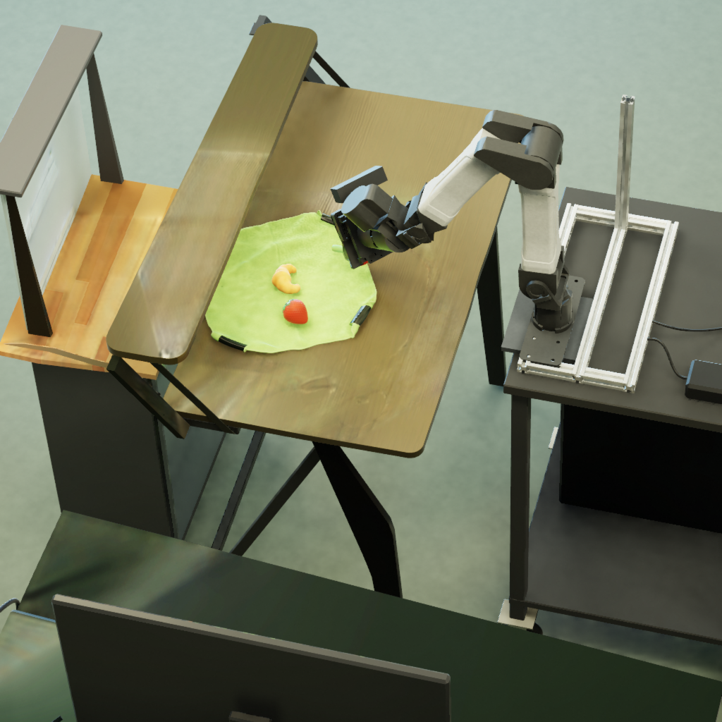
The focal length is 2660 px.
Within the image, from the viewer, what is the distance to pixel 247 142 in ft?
14.96

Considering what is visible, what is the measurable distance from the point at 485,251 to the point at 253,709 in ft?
3.76

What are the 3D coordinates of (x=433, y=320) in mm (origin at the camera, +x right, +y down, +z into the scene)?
(121, -68, 4446)

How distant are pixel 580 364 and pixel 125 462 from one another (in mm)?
952

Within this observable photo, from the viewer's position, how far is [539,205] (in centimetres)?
415.3

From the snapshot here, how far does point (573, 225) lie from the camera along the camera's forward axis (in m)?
4.54

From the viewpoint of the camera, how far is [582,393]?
4.30 meters

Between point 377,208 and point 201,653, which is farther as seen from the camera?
point 377,208

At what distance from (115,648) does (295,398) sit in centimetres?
78.9

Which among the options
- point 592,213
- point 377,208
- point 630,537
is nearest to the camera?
point 377,208

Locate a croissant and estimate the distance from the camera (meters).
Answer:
(280, 283), 4.484 meters

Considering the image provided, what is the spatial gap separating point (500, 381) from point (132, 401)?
2.969ft

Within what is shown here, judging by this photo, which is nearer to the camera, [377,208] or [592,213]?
[377,208]

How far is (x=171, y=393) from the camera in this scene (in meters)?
4.36

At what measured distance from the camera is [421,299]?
4.48m

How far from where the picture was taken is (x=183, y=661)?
3.65 meters

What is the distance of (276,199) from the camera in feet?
15.25

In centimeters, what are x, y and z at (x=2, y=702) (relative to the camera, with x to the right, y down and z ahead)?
(-54.4, 51.8, 403.5)
